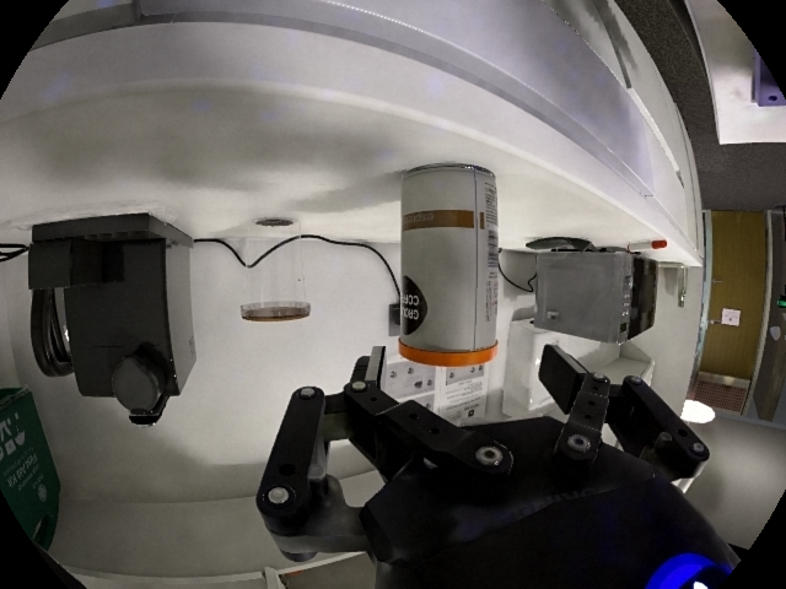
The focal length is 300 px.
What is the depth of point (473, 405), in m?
0.96
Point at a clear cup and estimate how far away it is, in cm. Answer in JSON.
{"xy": [268, 300], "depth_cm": 36.0}
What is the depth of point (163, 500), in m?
0.50
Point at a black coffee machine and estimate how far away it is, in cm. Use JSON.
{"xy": [152, 315], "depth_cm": 30.3}
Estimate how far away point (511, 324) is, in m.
1.01
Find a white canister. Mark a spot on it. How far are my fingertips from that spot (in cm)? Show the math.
Where the fingertips would meet: pixel (462, 352), depth ≈ 16.5 cm
White canister: pixel (435, 230), depth ≈ 18.6 cm
Forward = object depth − fingertip depth = 18.6 − 16.5 = 2.1 cm
Right of the fingertips ≈ -1.3 cm
Down from the fingertips ≈ -7.3 cm
Distance = √(forward² + right² + down²) = √(2.1² + (-1.3)² + (-7.3)²) = 7.7 cm
